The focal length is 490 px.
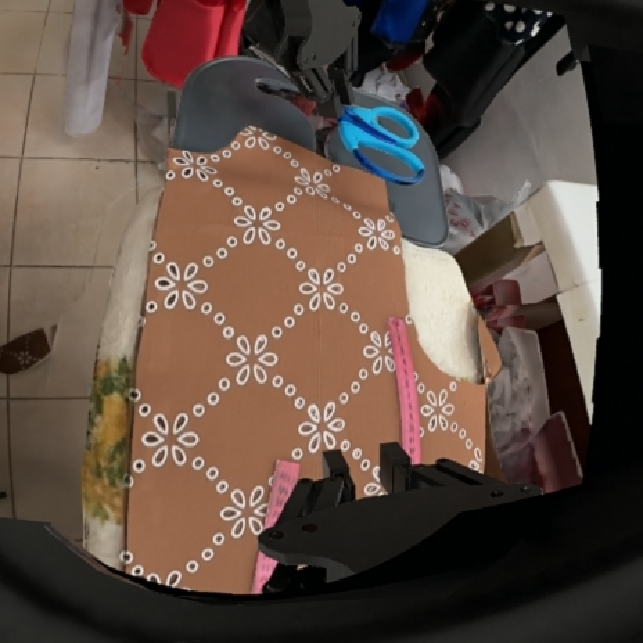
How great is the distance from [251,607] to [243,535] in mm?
323

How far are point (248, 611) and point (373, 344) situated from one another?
1.238ft

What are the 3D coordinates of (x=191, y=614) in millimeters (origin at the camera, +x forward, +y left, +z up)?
(16, 4, -11)

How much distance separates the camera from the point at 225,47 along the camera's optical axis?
709 millimetres

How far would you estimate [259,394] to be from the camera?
33.7 centimetres

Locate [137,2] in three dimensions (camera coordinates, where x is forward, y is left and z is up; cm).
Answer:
(72.5, 32.3, 59.2)

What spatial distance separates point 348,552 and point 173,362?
0.221 m

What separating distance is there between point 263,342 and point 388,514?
0.220 metres

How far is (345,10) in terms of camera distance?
0.316 m

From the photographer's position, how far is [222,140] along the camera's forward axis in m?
0.398

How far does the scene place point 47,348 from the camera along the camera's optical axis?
3.467 ft

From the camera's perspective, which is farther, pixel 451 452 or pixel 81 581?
pixel 451 452

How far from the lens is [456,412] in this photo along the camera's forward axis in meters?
0.415

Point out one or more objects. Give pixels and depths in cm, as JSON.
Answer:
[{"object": "ironing board cover", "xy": [115, 487], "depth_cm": 28.3}, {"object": "black garment", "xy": [467, 35], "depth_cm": 90.7}]

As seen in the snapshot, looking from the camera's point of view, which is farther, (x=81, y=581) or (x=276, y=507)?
(x=276, y=507)

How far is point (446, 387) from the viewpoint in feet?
1.366

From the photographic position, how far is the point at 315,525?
0.136 meters
